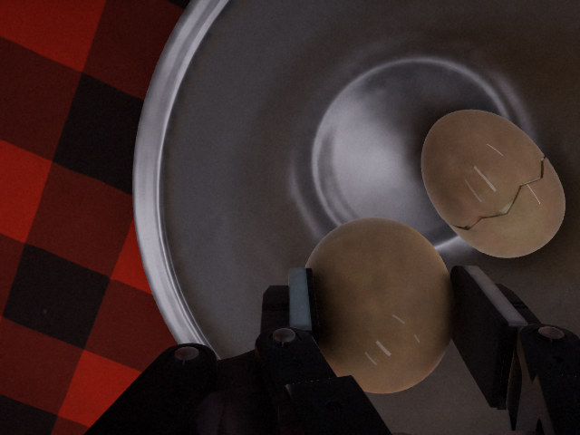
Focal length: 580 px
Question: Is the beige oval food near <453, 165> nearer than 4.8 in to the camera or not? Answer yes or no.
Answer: No

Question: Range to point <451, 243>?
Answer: 10.2 in

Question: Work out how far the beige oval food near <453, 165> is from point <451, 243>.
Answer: 2.4 in

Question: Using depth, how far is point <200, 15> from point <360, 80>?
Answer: 3.7 in

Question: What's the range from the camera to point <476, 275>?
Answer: 6.0 in

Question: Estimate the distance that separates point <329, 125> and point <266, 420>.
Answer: 5.9 in

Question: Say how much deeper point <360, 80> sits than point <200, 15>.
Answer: 3.1 in

